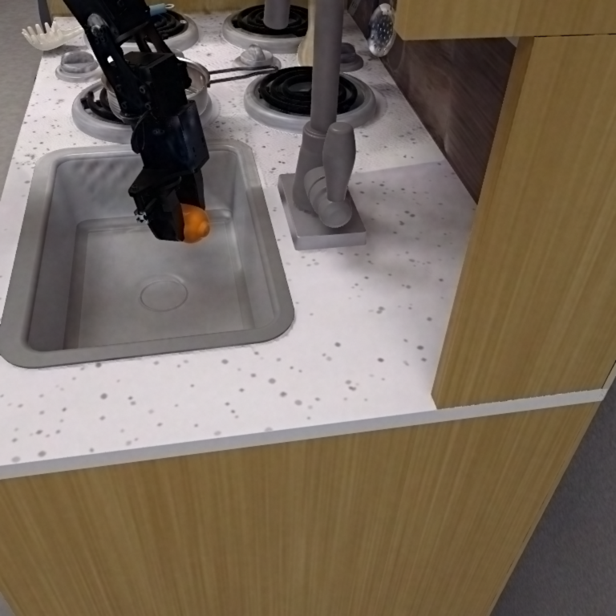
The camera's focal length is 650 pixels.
How far off is the tap spout located at x=329, y=42 from whoever took this picture? (Unit: meters) Just the number. 0.424
Find the depth of the cream utensil located at x=51, y=38. (Unit: meters) Just the number. 0.730
Under 1 m from the camera, the stove knob located at x=82, y=63? Reply YES or NO. YES
Compute the norm of the vector from the stove knob located at x=82, y=63 to the silver pot located at x=196, y=68. (Unit: meters) Just the number. 0.161
Determine the distance from the silver hanging skimmer located at x=390, y=42 to the orange vegetable located at x=194, y=220. (Unit: meters) Just the number. 0.310
Of the silver hanging skimmer located at x=390, y=42 and the tap lever located at x=334, y=152, which one is farther from the camera? silver hanging skimmer
Depth reading at the point at x=326, y=99? (Unit: meters) Just the number. 0.451
